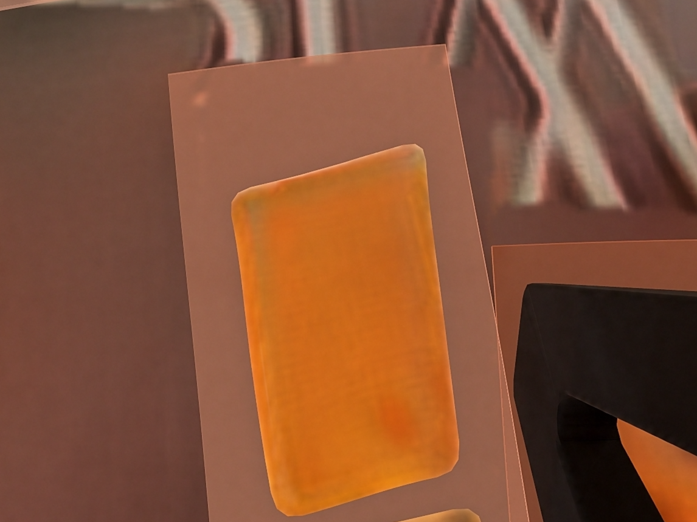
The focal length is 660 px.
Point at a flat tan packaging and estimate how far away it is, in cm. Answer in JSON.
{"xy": [323, 429], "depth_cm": 11.5}
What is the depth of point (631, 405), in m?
0.05
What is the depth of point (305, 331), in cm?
12.0
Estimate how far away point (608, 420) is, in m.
0.06
